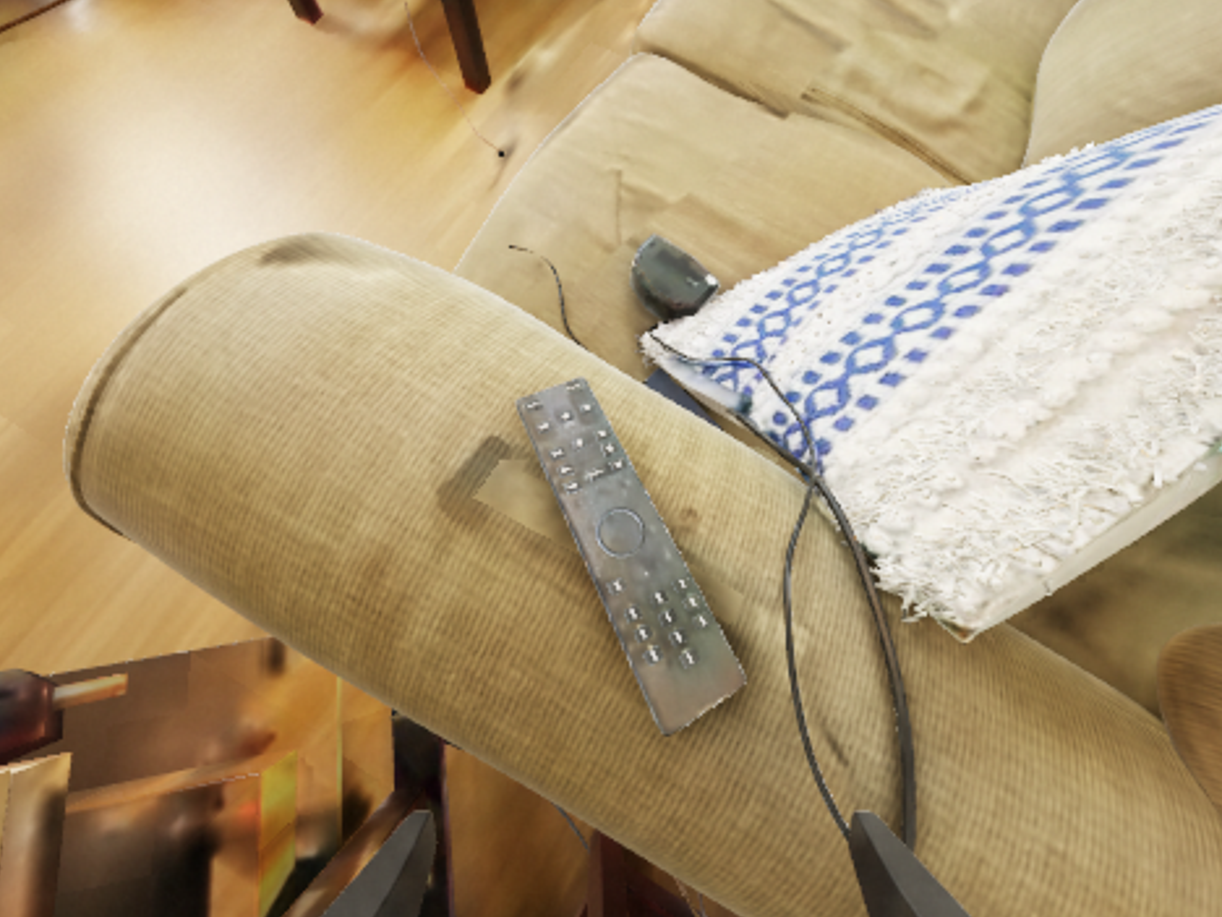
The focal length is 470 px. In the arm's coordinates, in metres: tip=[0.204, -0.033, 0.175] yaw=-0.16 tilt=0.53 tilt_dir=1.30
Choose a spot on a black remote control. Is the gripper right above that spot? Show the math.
Black remote control: pixel (583, 463)
Going straight down, the gripper lands at: (617, 680)
Error right in the image ≈ -0.018 m
Error up in the image ≈ 0.103 m
Image right, in the arm's axes = (cos(yaw), sin(yaw)) = (cos(-0.16), sin(-0.16)) = (0.987, -0.159)
Image up, in the arm's axes = (-sin(yaw), cos(yaw)) = (0.159, 0.987)
Move = error right * image right + error up * image up = -0.018 * (0.987, -0.159) + 0.103 * (0.159, 0.987) = (-0.001, 0.105) m
New position = tip + move = (0.204, -0.033) + (-0.001, 0.105) = (0.203, 0.072) m
Length of the move = sqrt((-0.001)^2 + 0.105^2) = 0.105 m
Lined up (within 0.02 m)? 0.105 >= 0.02, so no
